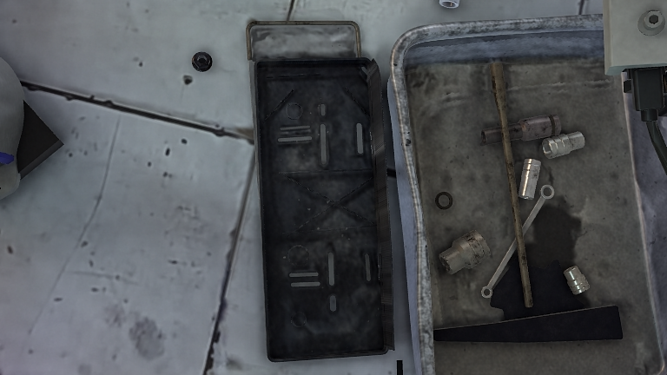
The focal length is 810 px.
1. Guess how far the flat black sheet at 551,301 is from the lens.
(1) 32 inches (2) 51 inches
(1)
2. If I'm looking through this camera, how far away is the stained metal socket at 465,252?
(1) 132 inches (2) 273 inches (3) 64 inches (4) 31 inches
(4)
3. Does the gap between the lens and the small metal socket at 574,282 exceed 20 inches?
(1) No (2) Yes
(2)
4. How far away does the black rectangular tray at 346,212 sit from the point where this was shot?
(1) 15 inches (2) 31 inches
(2)
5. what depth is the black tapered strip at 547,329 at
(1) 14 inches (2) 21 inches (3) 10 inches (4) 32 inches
(4)
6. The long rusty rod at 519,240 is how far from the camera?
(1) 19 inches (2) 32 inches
(2)
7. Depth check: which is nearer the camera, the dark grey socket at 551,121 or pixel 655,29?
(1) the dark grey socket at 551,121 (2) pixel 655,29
(2)
